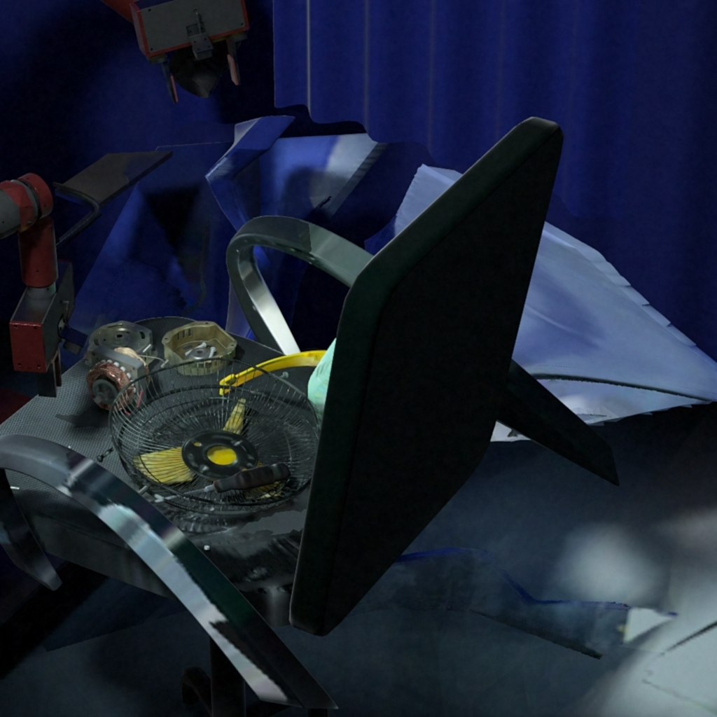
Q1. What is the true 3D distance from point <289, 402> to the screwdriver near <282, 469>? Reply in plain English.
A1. I get 0.16 m.

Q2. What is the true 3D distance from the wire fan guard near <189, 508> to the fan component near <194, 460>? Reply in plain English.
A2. I get 0.10 m.

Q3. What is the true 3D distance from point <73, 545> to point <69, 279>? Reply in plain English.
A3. I get 0.35 m.

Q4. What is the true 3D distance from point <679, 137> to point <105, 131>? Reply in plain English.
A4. I get 1.06 m.

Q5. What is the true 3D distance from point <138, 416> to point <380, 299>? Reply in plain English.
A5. I get 0.75 m.

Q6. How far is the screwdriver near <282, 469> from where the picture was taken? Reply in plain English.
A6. Close to 3.05 m.

